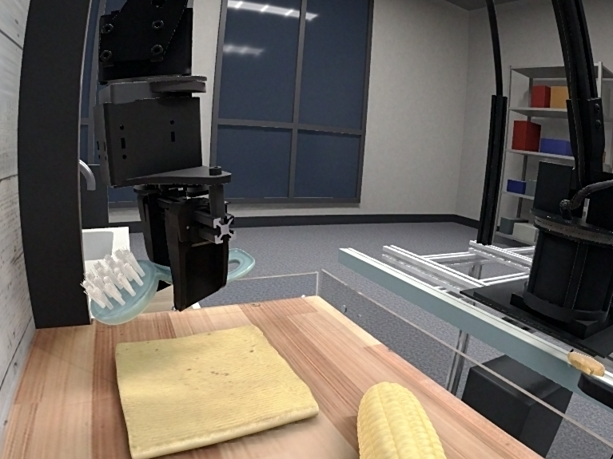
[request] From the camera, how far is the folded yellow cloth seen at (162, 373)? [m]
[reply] 0.211 metres or so.
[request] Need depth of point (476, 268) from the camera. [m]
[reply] It's about 0.661 metres away.
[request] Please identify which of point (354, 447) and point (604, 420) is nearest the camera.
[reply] Point (354, 447) is closer.
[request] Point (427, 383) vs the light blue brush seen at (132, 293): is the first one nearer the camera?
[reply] nope
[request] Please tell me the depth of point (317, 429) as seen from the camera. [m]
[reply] Around 0.183 metres.
